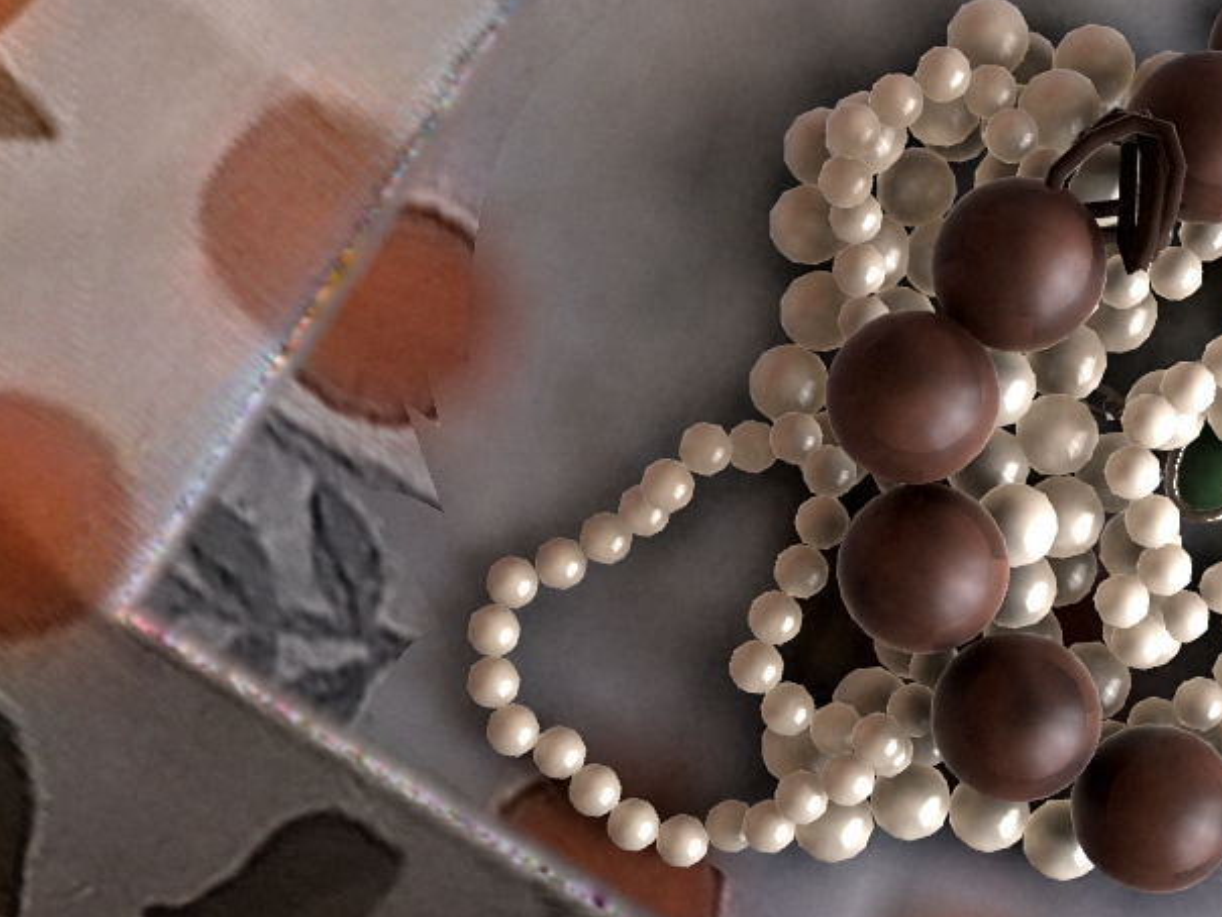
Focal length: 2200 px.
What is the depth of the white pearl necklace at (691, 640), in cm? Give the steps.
Physical size ≈ 3.3 cm
Edges: (619, 507), (795, 828)
Size in the image = sqrt((795 - 619)^2 + (828 - 507)^2) = 366 px
Depth = focal length * physical size / size in the image = 2200 * 3.3 / 366 = 19.8 cm
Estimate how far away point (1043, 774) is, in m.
0.181
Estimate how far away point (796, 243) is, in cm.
19.9
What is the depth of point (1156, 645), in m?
0.193
